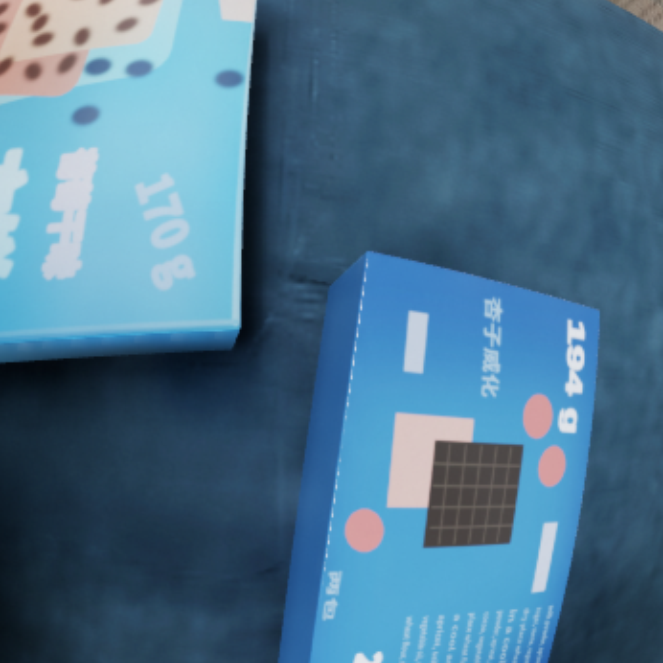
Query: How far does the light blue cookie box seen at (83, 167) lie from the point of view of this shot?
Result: 13.6 centimeters
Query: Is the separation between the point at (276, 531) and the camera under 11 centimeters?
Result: No
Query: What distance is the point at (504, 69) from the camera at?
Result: 24.8 centimeters
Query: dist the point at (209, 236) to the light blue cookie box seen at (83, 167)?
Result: 4.7 centimeters
